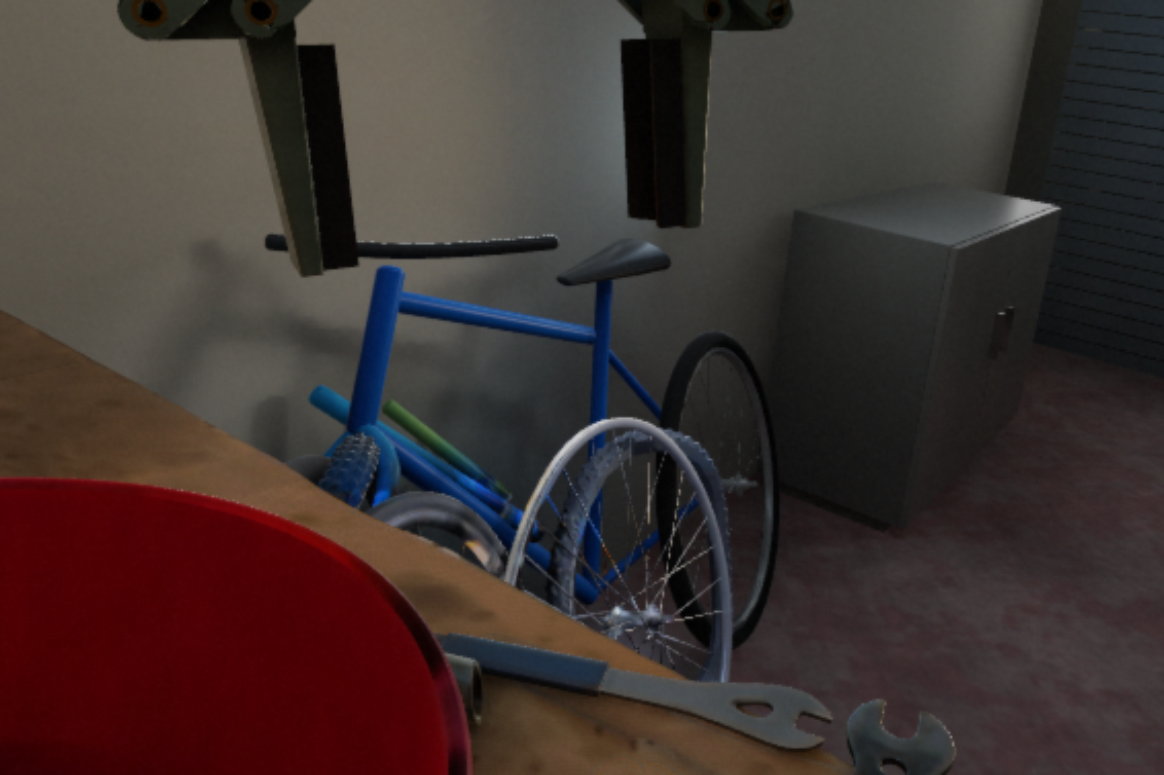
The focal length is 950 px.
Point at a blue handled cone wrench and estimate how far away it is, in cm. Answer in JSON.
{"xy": [774, 728], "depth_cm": 42.4}
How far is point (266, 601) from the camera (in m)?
0.204
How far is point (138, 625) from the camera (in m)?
0.213
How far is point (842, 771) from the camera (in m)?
0.408
